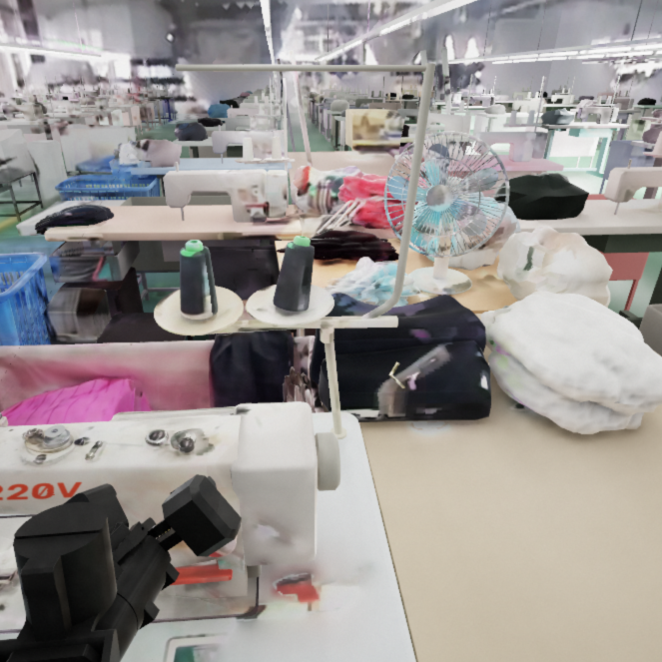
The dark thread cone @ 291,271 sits 78.2 centimetres from the camera.
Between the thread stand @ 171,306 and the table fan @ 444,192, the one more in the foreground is the thread stand.
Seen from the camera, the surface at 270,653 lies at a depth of 59.0 centimetres.
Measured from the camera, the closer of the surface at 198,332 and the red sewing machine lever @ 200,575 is the red sewing machine lever @ 200,575.
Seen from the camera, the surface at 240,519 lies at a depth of 44.1 centimetres.
